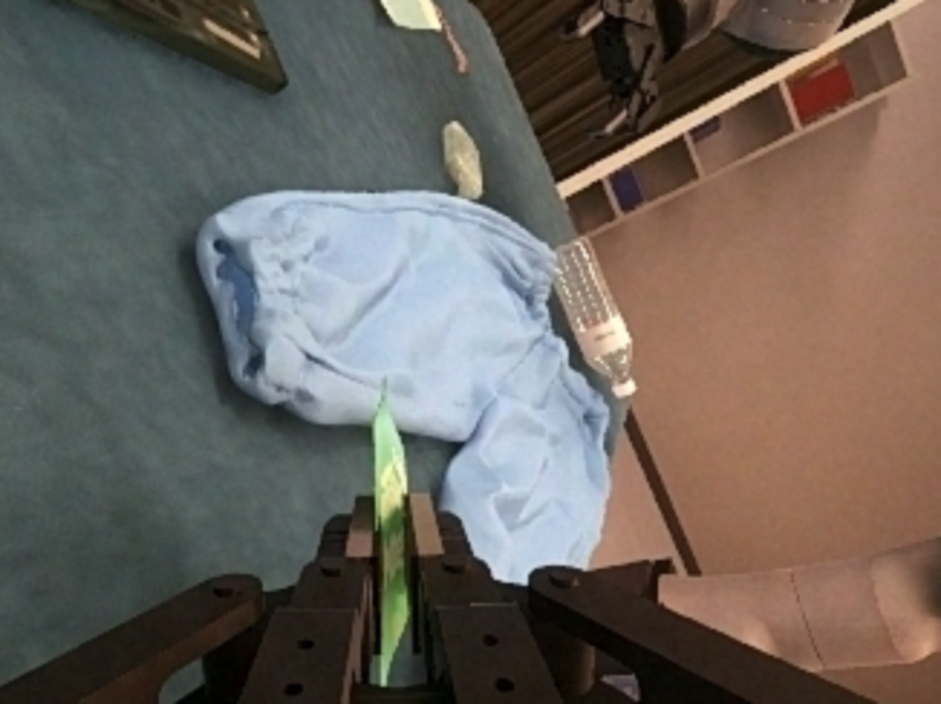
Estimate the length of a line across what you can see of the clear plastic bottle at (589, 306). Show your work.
Actual span ≈ 20.6 cm
Endpoints: (564, 245), (621, 383)
Span in pixels = √((621 - 564)² + (383 - 245)²) = 149 px
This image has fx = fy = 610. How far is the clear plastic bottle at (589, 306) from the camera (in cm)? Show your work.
Distance = focal length × actual span / span in pixels = 610 × 20.6 / 149 = 84.3 cm
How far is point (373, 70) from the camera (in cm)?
57.0
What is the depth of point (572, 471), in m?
0.59
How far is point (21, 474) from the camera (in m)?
0.21
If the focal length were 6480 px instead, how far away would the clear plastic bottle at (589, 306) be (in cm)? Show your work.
Distance = focal length × actual span / span in pixels = 6480 × 20.6 / 149 = 895.9 cm
